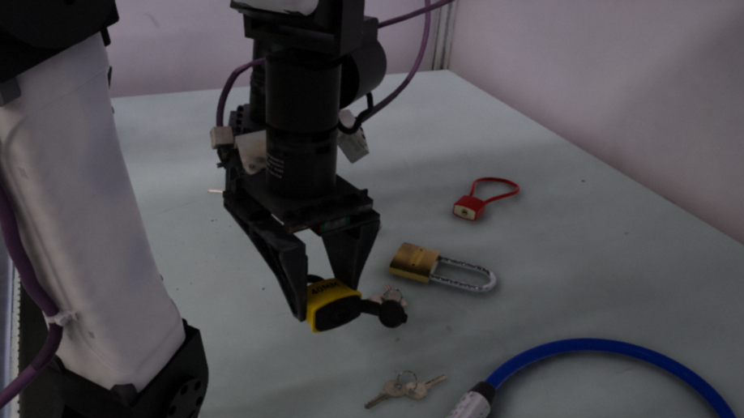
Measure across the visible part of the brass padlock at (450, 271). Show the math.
True size ~ 11.4 cm
Edges: (393, 256), (495, 283)
Size in pixels = sqrt((495 - 393)**2 + (283 - 256)**2) = 106 px
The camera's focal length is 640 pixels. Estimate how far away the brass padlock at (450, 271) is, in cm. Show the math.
Distance from the camera = focal length * true size / size in pixels = 640 * 11.4 / 106 = 68.8 cm
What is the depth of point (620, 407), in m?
0.565
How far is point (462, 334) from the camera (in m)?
0.638
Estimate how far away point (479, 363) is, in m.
0.604
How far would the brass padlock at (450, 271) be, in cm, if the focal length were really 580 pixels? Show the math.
Distance from the camera = focal length * true size / size in pixels = 580 * 11.4 / 106 = 62.4 cm
